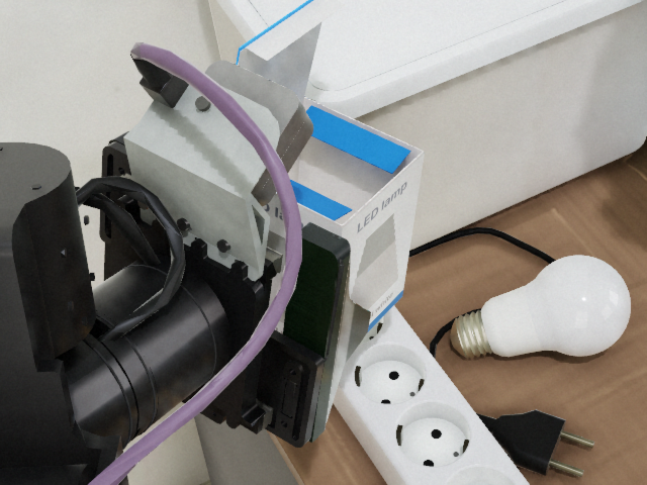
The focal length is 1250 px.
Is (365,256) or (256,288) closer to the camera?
(256,288)

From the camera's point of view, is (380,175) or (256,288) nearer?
(256,288)

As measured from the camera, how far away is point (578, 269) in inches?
27.05

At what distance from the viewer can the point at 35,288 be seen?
399mm

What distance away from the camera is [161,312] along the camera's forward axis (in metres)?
0.475

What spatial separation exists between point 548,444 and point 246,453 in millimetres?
276

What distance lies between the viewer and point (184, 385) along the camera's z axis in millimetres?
482

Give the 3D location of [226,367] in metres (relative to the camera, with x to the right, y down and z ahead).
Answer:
(-0.031, 0.040, 0.399)

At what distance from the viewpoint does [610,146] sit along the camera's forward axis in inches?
30.99

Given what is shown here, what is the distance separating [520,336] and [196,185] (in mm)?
295

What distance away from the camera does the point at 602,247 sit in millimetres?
768

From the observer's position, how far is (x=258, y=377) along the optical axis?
1.694ft

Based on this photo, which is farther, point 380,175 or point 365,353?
point 365,353

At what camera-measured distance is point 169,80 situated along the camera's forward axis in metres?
0.455

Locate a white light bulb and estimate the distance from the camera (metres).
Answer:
[556,311], 0.683 metres

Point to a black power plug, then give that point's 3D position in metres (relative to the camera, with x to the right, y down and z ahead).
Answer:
(524, 437), at (0.108, 0.105, 0.672)

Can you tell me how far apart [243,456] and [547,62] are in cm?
37.4

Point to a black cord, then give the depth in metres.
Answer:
[513,239], 0.770 metres

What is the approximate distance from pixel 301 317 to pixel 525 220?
315 millimetres

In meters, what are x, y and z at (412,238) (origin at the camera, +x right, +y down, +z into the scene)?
(0.054, -0.002, 0.757)
